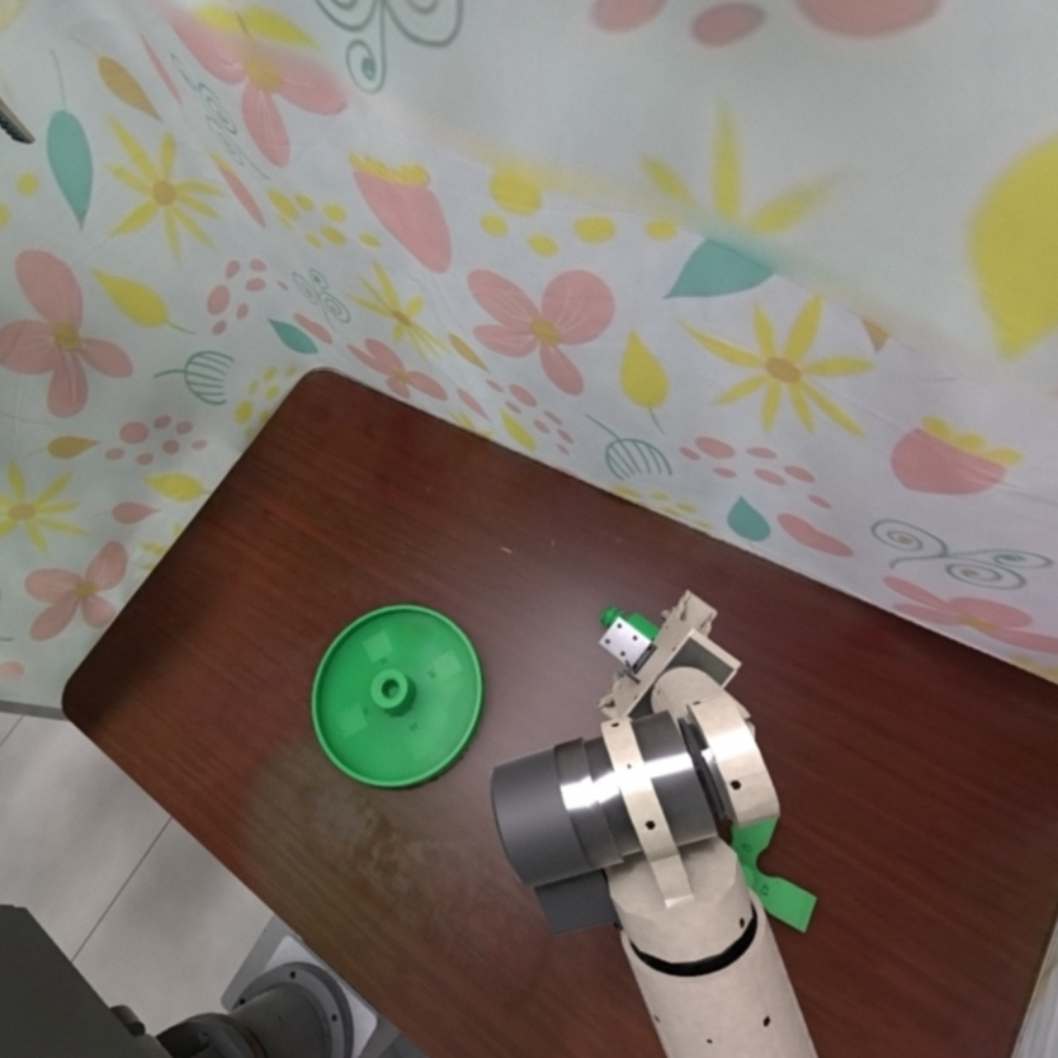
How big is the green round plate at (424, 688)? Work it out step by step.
Real size ≈ 20.6 cm
Opposite edges: (333, 762), (462, 633)
Apparent size = √((462 − 333)² + (762 − 633)²) = 182 px
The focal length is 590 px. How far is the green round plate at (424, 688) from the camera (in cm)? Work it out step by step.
Depth = focal length × real size ÷ apparent size = 590 × 20.6 ÷ 182 = 66.8 cm
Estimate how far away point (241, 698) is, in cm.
73.8
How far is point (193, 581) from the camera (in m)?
0.819
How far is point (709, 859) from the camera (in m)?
0.280
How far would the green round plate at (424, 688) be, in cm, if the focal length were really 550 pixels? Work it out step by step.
Depth = focal length × real size ÷ apparent size = 550 × 20.6 ÷ 182 = 62.3 cm
